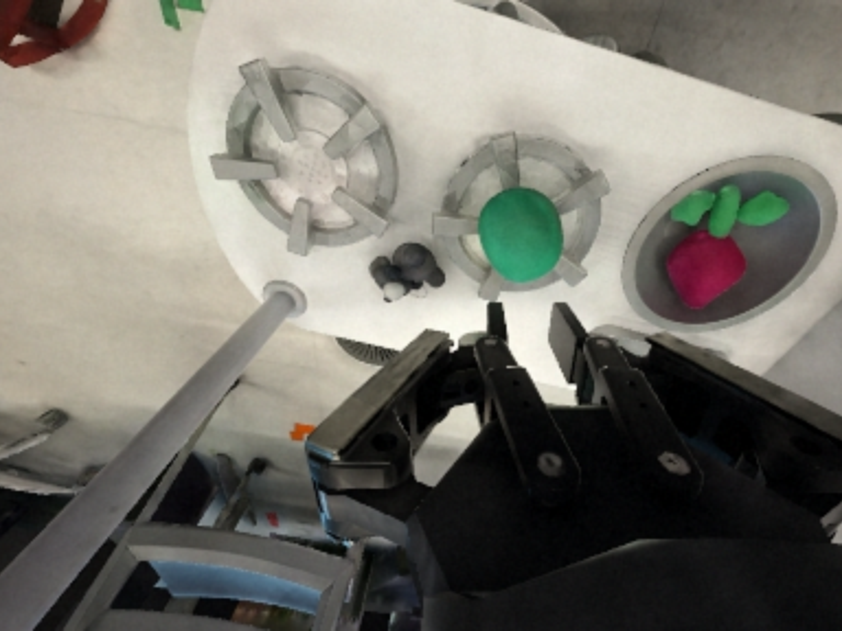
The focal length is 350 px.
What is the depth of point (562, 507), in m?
0.07
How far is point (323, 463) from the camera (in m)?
0.08
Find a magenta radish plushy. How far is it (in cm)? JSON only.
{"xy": [698, 285], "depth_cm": 33.1}
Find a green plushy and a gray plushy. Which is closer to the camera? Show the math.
Green plushy: at (516, 242), depth: about 23.7 cm
Gray plushy: at (404, 264), depth: about 30.0 cm
Comparison: 23.7 < 30.0
Closer: green plushy
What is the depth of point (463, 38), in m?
0.23
